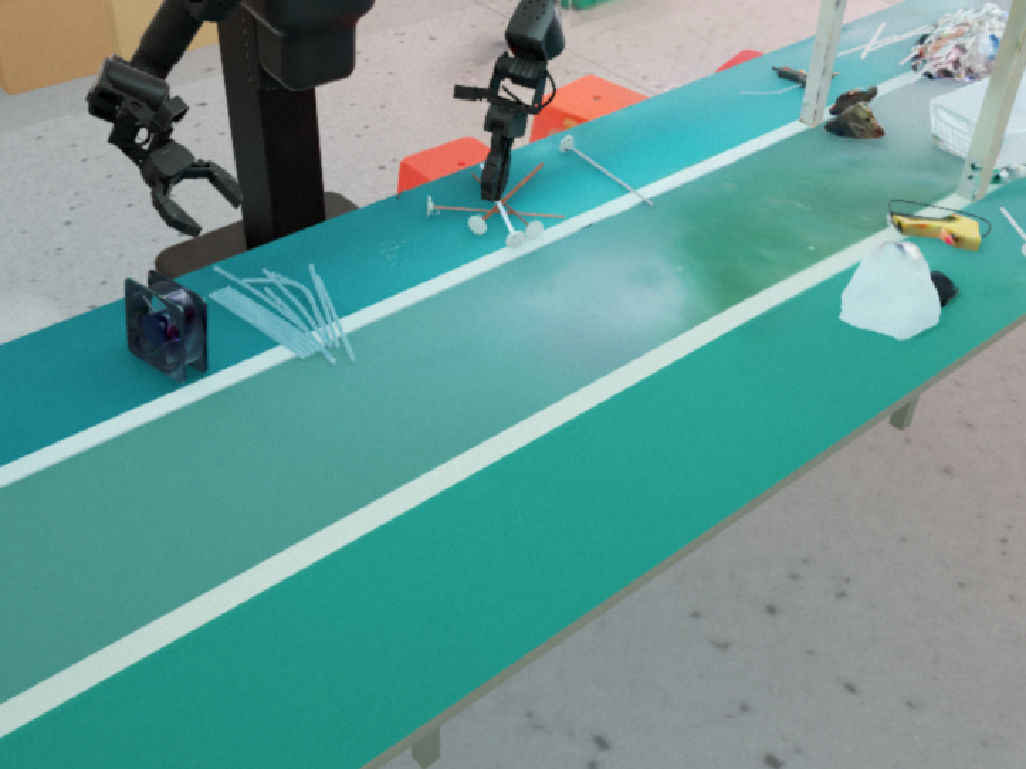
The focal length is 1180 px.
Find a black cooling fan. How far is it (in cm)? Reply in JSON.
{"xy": [172, 351], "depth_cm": 202.4}
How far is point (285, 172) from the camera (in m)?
2.819
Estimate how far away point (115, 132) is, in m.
2.100
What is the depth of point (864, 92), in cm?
279.6
